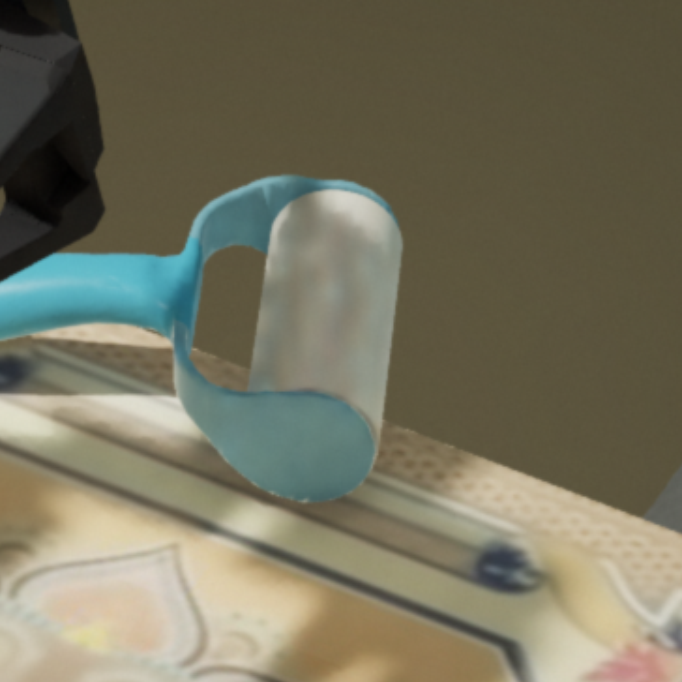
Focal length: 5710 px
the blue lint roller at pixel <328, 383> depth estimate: 1.62 m
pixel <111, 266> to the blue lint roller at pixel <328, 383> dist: 0.08 m
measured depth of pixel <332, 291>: 1.65 m
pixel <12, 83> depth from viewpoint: 1.46 m
